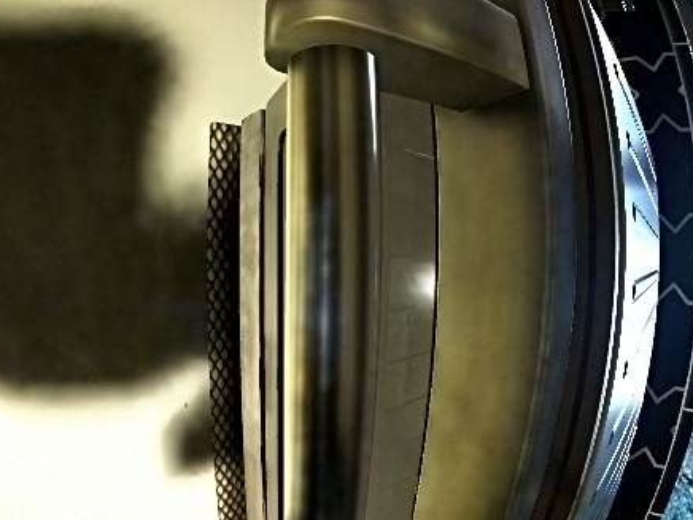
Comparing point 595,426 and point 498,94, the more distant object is point 595,426.
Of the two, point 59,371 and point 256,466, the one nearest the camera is point 59,371.
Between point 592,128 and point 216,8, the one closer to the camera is point 592,128.
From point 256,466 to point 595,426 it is 22.7 centimeters.
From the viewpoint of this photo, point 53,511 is 18.2 centimeters away.
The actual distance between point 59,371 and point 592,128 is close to 30.0 centimeters.
